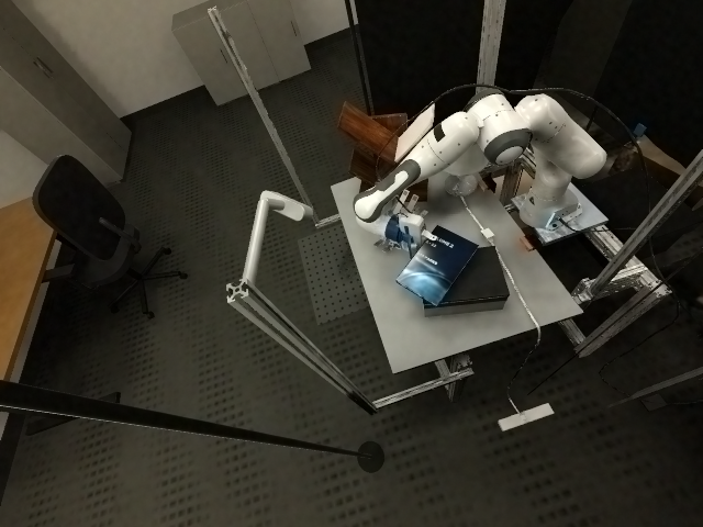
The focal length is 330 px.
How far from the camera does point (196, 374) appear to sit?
2.131m

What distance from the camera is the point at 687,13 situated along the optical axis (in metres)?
1.204

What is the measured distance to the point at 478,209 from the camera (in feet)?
4.189

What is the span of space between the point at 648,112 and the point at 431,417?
1777 millimetres

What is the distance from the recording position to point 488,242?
3.886 feet

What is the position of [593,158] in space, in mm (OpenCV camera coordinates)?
(701, -304, 943)

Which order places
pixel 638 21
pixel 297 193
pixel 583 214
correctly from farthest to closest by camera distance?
pixel 297 193, pixel 638 21, pixel 583 214

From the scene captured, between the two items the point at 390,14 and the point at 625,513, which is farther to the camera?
the point at 625,513

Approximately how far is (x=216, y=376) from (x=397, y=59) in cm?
202.3

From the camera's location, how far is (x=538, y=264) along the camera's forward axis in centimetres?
110.5

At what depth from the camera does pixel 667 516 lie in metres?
1.326

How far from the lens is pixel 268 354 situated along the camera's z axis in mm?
2094

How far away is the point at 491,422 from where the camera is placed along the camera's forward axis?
1.630 meters

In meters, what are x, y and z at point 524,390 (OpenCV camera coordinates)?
(0.887, 0.651, 1.671)

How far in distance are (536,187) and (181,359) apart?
2.294 m

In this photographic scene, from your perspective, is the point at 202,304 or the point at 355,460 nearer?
the point at 355,460

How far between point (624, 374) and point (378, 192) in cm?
161.0
